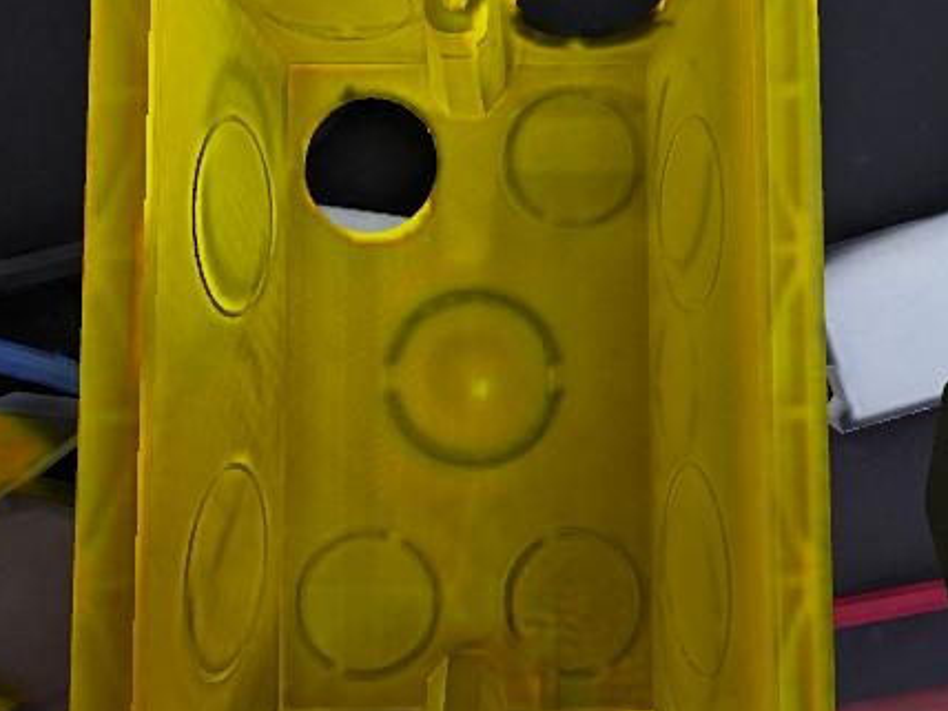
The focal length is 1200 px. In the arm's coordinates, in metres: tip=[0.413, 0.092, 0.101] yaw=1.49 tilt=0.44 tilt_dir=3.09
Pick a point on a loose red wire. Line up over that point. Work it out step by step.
Loose red wire: at (938, 596)
Going straight down, the gripper lands at: (467, 371)
Error right in the image: about 0.065 m
Error up in the image: about -0.031 m
Image right, in the arm's axes = (cos(yaw), sin(yaw)) = (cos(1.49), sin(1.49)) = (0.081, 0.997)
Image up, in the arm's axes = (-sin(yaw), cos(yaw)) = (-0.997, 0.081)
Move = error right * image right + error up * image up = 0.065 * (0.081, 0.997) + (-0.031) * (-0.997, 0.081) = (0.036, 0.062) m
New position = tip + move = (0.413, 0.092) + (0.036, 0.062) = (0.449, 0.154) m
Length of the move = sqrt(0.036^2 + 0.062^2) = 0.072 m
Lined up already (within 0.02 m)? 0.072 >= 0.02, so no
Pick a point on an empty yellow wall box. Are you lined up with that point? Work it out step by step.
Empty yellow wall box: at (552, 386)
Going straight down, the gripper lands at: (467, 371)
Error right in the image: about 0.011 m
Error up in the image: about -0.002 m
Image right, in the arm's axes = (cos(yaw), sin(yaw)) = (cos(1.49), sin(1.49)) = (0.081, 0.997)
Image up, in the arm's axes = (-sin(yaw), cos(yaw)) = (-0.997, 0.081)
Move = error right * image right + error up * image up = 0.011 * (0.081, 0.997) + (-0.002) * (-0.997, 0.081) = (0.003, 0.011) m
New position = tip + move = (0.413, 0.092) + (0.003, 0.011) = (0.416, 0.103) m
Length of the move = sqrt(0.003^2 + 0.011^2) = 0.011 m
Lined up (within 0.02 m)? 0.011 < 0.02, so yes
